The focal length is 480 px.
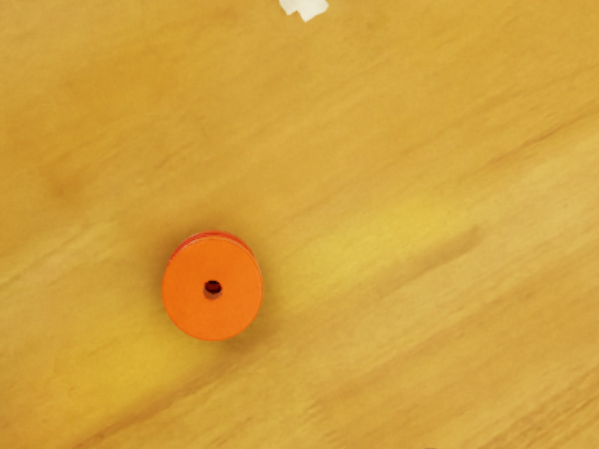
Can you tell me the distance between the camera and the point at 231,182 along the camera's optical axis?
190mm

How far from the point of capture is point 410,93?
19.5 centimetres

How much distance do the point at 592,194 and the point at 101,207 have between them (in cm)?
19.7

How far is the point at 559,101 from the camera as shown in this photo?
20.3cm

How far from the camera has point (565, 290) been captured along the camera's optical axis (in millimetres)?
212

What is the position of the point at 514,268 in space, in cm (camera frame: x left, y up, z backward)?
(-8.3, -1.5, -20.9)

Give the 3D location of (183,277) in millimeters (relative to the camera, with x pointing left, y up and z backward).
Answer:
(44, -17, -172)

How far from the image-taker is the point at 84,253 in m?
0.186

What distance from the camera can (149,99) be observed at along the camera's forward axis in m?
0.182

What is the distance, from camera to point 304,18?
185 millimetres

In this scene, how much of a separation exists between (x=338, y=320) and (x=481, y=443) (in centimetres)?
7.5

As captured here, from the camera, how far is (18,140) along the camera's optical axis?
177mm

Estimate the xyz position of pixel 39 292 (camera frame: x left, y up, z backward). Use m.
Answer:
(0.106, -0.025, -0.186)

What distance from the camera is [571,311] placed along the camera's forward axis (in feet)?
0.700
